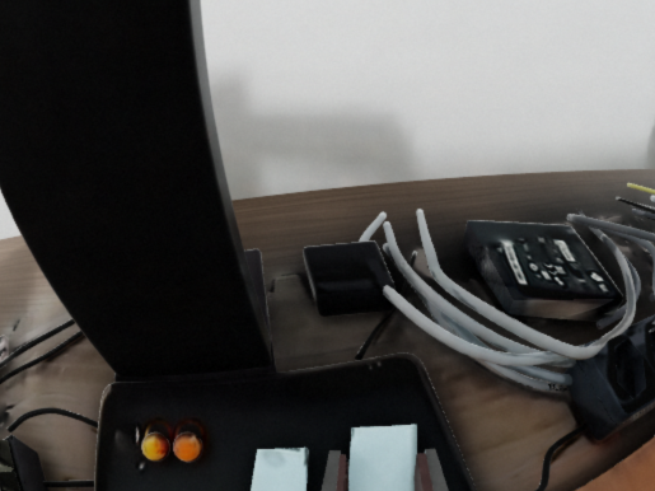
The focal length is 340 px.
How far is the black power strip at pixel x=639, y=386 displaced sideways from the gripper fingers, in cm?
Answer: Roughly 13.2cm to the right.
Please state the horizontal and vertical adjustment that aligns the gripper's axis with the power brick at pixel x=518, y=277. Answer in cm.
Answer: You'd move 8.9cm to the right and 4.0cm up.
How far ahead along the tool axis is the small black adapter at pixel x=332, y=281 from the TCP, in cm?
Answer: The small black adapter at pixel x=332, y=281: 10.0cm.
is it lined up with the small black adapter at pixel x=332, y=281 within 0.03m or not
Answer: no
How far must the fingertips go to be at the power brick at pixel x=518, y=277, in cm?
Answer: roughly 14.5cm
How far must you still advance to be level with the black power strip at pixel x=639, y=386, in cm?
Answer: I'd say 2.4cm.
